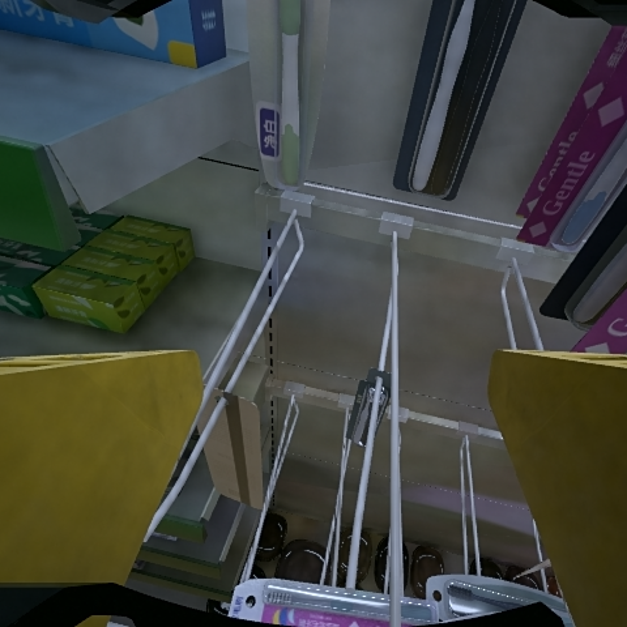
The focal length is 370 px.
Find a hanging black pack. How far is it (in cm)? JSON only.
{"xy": [474, 59], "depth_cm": 23.7}
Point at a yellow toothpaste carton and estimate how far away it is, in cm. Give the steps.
Position in the image: (62, 284)
Edge pixels: (83, 323), (94, 273)
Span in pixels = √((94 - 83)² + (323 - 273)²) = 51 px
Real span ≈ 5.1 cm
Distance = focal length · real span / span in pixels = 370 · 5.1 / 51 = 37.0 cm
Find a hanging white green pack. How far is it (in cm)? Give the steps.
Position in the image: (291, 109)
Edge pixels: (252, 96), (321, 96)
Span in pixels = 321 - 252 = 69 px
Real span ≈ 4.7 cm
Distance = focal length · real span / span in pixels = 370 · 4.7 / 69 = 25.2 cm
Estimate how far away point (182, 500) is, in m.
0.435
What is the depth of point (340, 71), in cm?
30.5
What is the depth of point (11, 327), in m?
0.350
